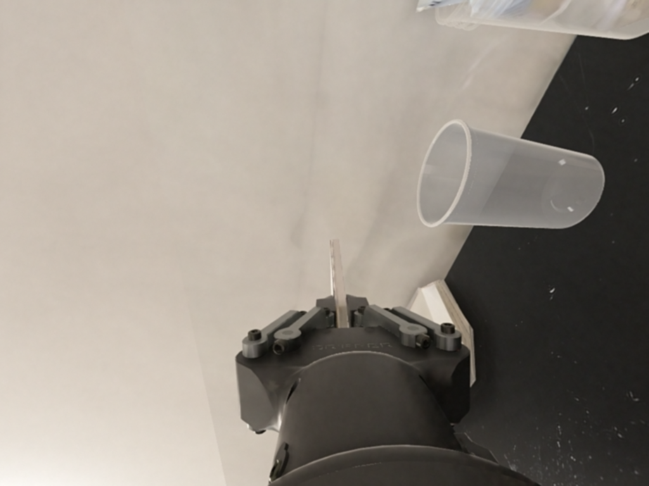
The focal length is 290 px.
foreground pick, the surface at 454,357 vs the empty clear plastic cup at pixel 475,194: the surface at 454,357
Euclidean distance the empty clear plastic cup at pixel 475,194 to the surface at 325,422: 187 mm
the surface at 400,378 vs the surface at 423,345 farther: the surface at 423,345
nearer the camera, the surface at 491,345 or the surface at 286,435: the surface at 286,435
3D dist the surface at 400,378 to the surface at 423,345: 40 mm
